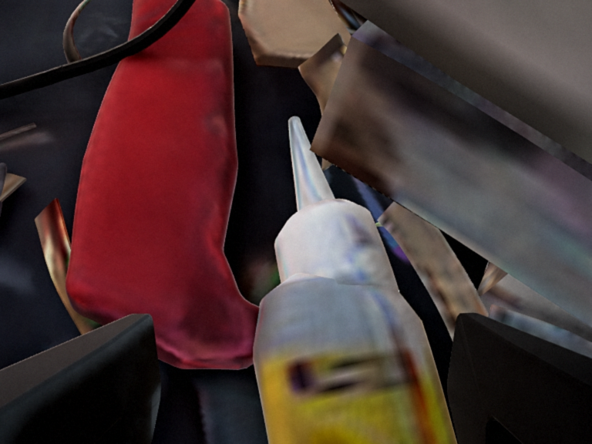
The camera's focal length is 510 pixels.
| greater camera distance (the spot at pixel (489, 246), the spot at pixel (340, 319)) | the spot at pixel (340, 319) |
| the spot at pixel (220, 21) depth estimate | 145 millimeters |
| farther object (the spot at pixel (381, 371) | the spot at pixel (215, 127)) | the spot at pixel (215, 127) |
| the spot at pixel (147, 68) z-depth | 130 millimeters |
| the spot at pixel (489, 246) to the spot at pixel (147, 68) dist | 98 millimeters |
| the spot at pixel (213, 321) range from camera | 97 millimeters |
